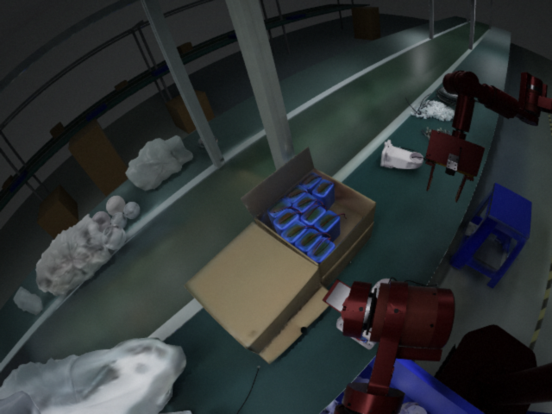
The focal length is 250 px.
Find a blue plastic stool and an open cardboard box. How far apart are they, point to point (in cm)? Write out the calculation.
Blue plastic stool: at (503, 222), depth ≈ 82.8 cm
Open cardboard box: at (300, 164), depth ≈ 61.5 cm
Offset across the image ≈ 102.1 cm
Depth offset = 82.8 - 61.5 = 21.3 cm
Total distance = sqrt(offset across the image^2 + depth offset^2) = sqrt(102.1^2 + 21.3^2) = 104.3 cm
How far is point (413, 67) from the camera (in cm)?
136.6
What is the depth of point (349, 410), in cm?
16.4
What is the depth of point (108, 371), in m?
0.395
